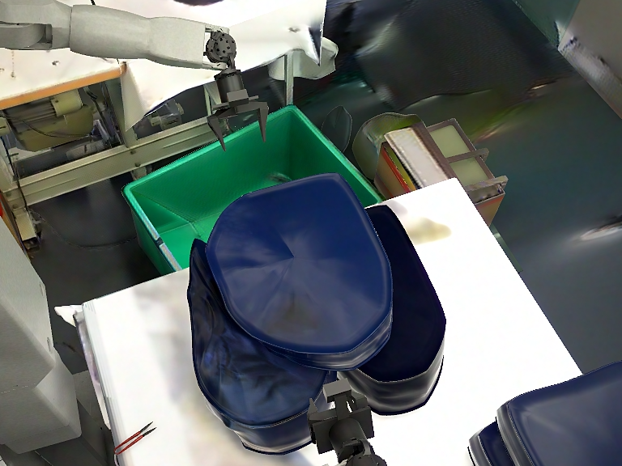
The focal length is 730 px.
Operator: What's the 3D distance the point at (331, 220) to the point at (340, 208)?
A) 0.01m
B) 0.02m
C) 0.05m
D) 0.03m
Robot: C
Operator: Tell me how far into the scene the point at (290, 217) sits, measured from the camera.
A) 0.81m
B) 1.65m
C) 0.39m
D) 3.38m
Robot: B
Operator: Can you measure the point at (202, 165) to the point at (182, 230)?
A) 0.34m
B) 0.16m
C) 0.71m
Robot: A
Operator: If I'm looking through this camera, how far away is the point at (182, 230)?
A) 4.13m
B) 6.07m
C) 1.91m
D) 2.81m
Robot: D
Operator: Less than 4.1m from the camera: is that where the point at (91, 459) is?
A) No
B) Yes
Robot: B
Operator: In the actual world, the point at (296, 184) is how far from the point at (91, 459)?
A) 0.46m
B) 0.22m
C) 2.05m
D) 0.97m
Robot: D
Operator: Compute the depth of the point at (331, 220) in camera coordinates.
A) 1.65m
B) 1.05m
Robot: A
